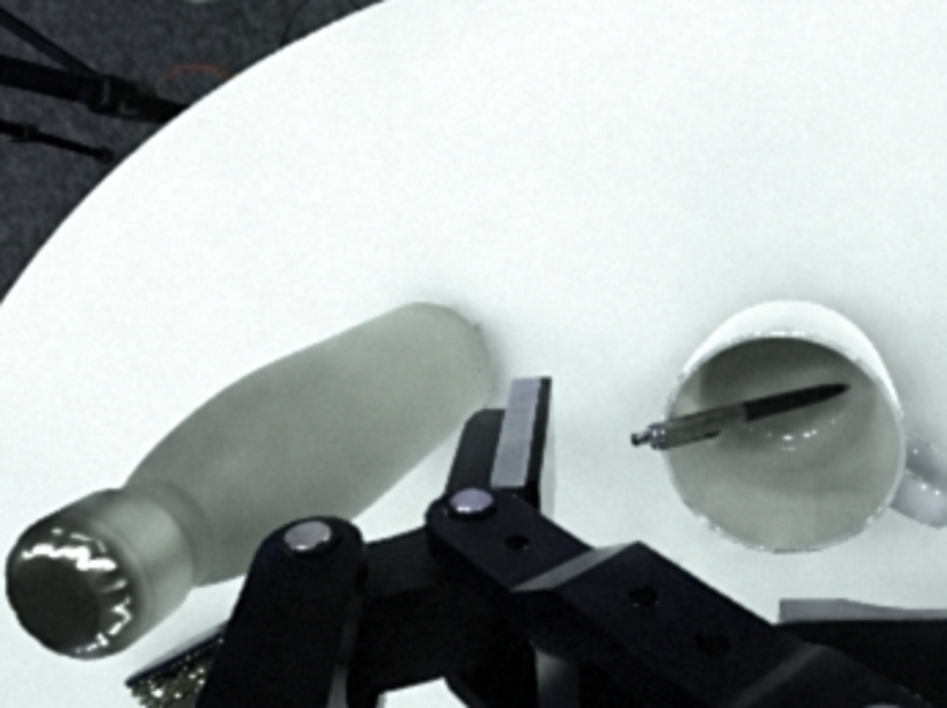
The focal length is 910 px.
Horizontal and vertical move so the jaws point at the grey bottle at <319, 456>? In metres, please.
left 0.131 m; down 0.083 m
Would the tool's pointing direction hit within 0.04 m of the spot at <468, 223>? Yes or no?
no
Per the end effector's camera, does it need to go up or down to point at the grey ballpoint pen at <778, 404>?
down
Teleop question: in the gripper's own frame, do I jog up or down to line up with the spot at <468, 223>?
down
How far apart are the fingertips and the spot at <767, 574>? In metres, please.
approx. 0.321 m
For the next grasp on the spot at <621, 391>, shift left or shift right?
left
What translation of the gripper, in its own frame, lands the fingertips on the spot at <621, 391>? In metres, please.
left 0.022 m; down 0.125 m; forward 0.264 m
